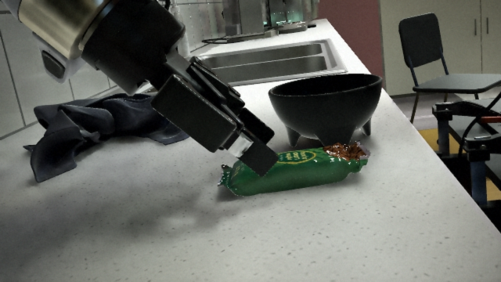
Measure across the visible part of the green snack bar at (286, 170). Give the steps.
Physical span ≈ 12.9 cm
Edge pixels: (217, 182), (368, 157)
Span in the image = √((368 - 217)² + (182 - 157)²) = 153 px
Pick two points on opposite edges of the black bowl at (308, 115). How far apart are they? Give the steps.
Physical span ≈ 10.2 cm
Edge pixels: (277, 114), (376, 106)
Span in the image = √((376 - 277)² + (114 - 106)²) = 99 px
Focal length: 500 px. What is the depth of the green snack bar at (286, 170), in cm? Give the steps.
Depth = focal length × physical span / span in the image = 500 × 12.9 / 153 = 42.2 cm
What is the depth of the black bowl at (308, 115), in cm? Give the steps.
Depth = focal length × physical span / span in the image = 500 × 10.2 / 99 = 51.5 cm
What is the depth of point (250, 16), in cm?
231.7
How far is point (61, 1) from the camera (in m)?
0.35
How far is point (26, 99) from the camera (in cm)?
90.3
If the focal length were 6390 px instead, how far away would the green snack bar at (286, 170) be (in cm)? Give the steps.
Depth = focal length × physical span / span in the image = 6390 × 12.9 / 153 = 538.8 cm
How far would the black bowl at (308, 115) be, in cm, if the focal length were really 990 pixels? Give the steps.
Depth = focal length × physical span / span in the image = 990 × 10.2 / 99 = 102.0 cm
